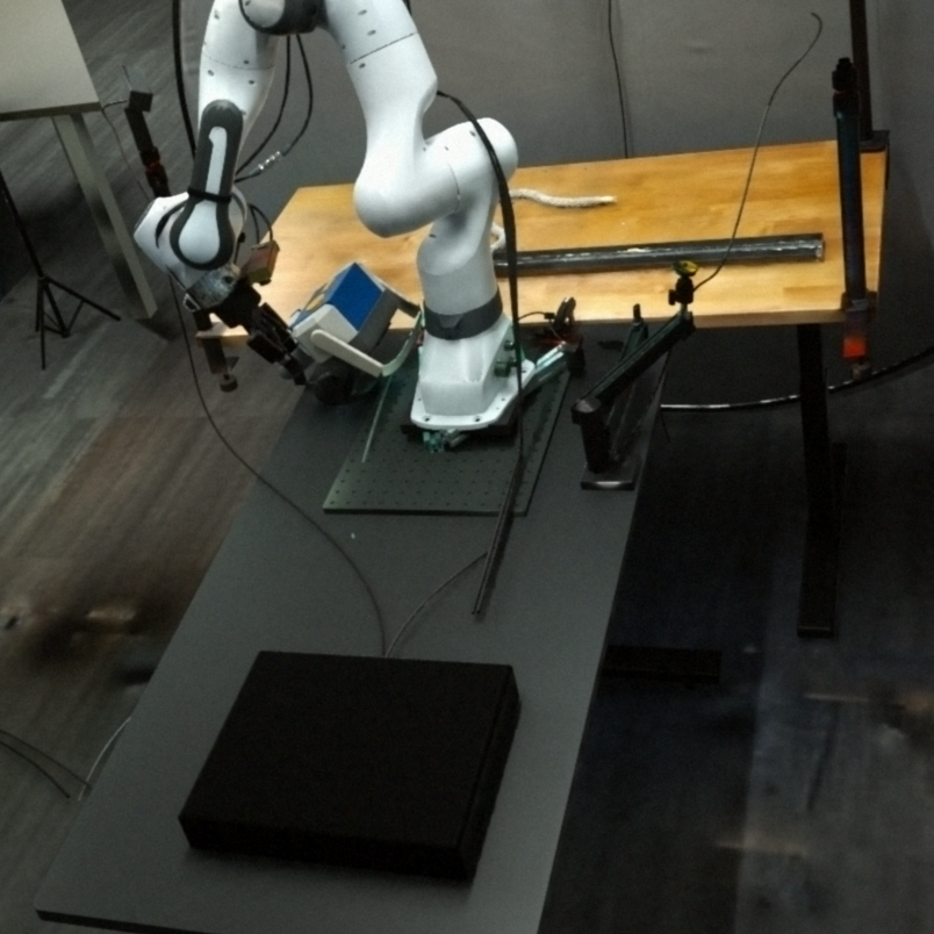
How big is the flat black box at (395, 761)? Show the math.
Actual size ≈ 33.5 cm
Endpoints: (214, 740), (496, 774)
Apparent size = √((496 − 214)² + (774 − 740)²) = 284 px
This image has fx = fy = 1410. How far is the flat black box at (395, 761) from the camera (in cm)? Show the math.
Distance from the camera = focal length × actual size / apparent size = 1410 × 33.5 / 284 = 166.3 cm
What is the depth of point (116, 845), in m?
1.641
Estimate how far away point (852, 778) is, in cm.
236.7
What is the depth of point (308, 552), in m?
2.004
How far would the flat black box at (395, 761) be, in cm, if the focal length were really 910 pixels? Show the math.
Distance from the camera = focal length × actual size / apparent size = 910 × 33.5 / 284 = 107.3 cm
